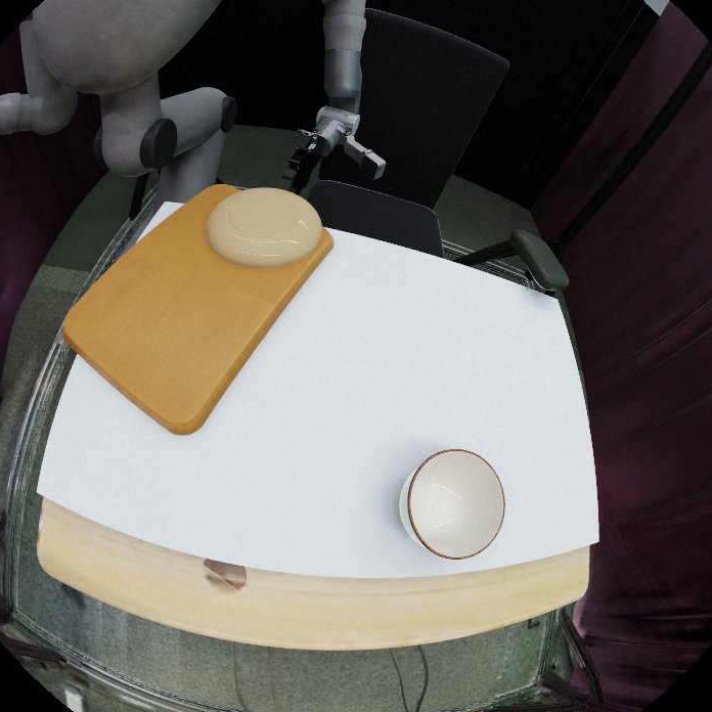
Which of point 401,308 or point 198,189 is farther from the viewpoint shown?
point 198,189

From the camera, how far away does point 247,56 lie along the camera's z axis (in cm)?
127.8

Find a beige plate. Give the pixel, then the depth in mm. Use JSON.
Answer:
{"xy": [290, 226], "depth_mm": 420}

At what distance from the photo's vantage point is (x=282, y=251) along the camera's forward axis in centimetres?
40.9

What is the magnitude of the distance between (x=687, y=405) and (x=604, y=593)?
0.846 metres

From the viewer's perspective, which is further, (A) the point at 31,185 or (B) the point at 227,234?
(A) the point at 31,185

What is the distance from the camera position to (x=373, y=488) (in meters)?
0.334

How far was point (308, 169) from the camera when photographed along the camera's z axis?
49.9 cm

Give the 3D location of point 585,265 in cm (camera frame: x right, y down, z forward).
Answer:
(138.7, -53.2, 153.1)

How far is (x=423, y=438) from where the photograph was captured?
14.79 inches

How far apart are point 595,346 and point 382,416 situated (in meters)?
1.611

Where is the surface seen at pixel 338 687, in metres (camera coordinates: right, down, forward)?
(-0.057, 1.043, 0.617)

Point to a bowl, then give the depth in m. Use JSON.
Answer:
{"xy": [448, 492], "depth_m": 0.344}

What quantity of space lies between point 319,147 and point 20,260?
4.632 ft

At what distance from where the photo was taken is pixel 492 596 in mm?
313

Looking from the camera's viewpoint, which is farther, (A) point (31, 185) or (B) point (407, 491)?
(A) point (31, 185)

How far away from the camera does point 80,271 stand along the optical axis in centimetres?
99.2

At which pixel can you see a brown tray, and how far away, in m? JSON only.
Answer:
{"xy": [174, 324], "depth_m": 0.340}

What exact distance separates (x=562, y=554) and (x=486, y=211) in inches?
81.69

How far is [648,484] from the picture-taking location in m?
0.851
